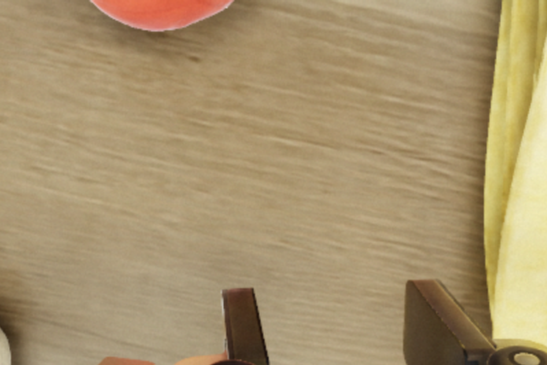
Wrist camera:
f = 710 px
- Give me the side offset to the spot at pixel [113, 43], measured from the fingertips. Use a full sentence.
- To line the gripper up with the spot at pixel [113, 43], it needs to move 0.054 m left.
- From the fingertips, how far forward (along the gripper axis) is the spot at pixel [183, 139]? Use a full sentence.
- For the fingertips to be even with the spot at pixel [183, 139], the arm must advance 0.062 m.
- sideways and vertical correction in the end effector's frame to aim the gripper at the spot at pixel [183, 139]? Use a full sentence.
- Aligning the claw with the spot at pixel [183, 139] in the end effector's frame takes 0.034 m left and 0.031 m up.
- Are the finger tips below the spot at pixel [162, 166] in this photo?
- Yes.
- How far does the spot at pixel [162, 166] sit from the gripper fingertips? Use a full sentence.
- From the end effector fingertips to the spot at pixel [162, 166] it is 0.077 m.
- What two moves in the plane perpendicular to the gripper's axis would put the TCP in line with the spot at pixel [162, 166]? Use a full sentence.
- The alignment correction needed for the spot at pixel [162, 166] in the gripper's frame is 0.041 m left and 0.023 m up.
